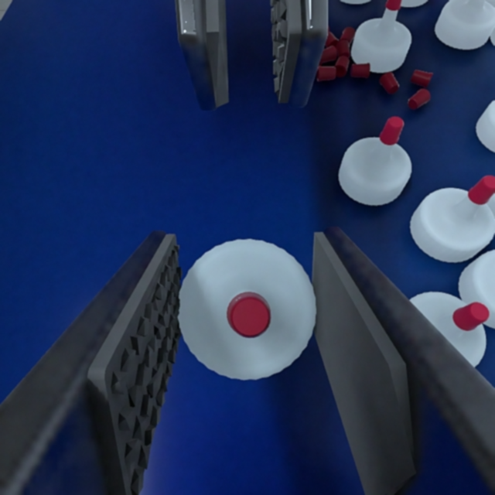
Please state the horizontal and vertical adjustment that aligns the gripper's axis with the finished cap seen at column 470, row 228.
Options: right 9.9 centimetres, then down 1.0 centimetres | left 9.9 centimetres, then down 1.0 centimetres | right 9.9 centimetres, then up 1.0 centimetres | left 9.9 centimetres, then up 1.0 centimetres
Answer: right 9.9 centimetres, then down 1.0 centimetres
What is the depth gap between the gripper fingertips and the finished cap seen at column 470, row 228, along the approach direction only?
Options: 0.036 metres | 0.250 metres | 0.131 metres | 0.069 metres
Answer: 0.069 metres
